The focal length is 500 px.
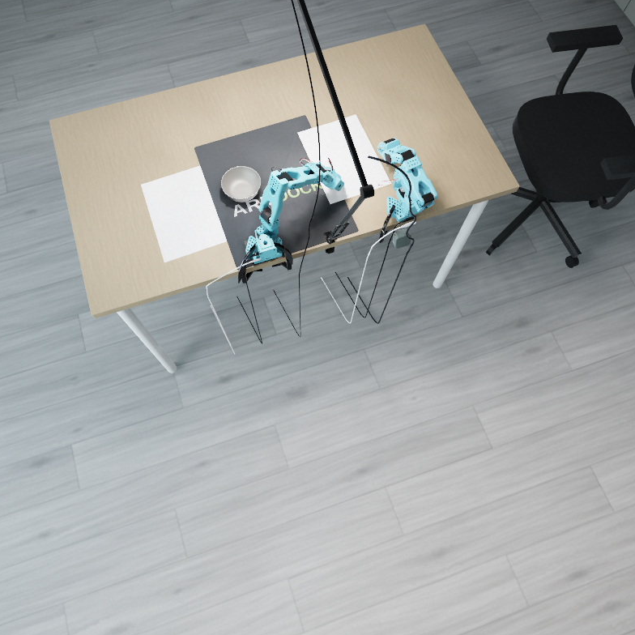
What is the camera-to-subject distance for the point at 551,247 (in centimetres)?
240.2

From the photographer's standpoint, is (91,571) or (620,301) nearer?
(91,571)

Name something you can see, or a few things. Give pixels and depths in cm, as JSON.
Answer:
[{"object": "metal bowl", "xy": [240, 177], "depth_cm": 160.3}]

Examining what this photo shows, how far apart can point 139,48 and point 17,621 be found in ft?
9.305

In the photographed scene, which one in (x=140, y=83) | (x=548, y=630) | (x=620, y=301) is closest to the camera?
(x=548, y=630)

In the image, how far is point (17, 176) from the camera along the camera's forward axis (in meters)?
2.508

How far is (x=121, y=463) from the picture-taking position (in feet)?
6.431

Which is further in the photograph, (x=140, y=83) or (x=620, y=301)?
(x=140, y=83)

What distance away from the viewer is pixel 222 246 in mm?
1515

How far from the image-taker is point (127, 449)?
1982 mm

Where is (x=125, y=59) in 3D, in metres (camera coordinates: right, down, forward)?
(-1.052, -1.410, 2.828)

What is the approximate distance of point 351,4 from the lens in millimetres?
3025

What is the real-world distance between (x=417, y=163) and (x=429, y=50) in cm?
65.2

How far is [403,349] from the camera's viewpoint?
85.89 inches

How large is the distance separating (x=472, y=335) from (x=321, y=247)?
1.003 m

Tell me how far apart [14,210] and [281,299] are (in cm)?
138.1

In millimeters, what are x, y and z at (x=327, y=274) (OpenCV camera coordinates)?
(46, -193, 2320)

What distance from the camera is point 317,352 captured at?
2.167 metres
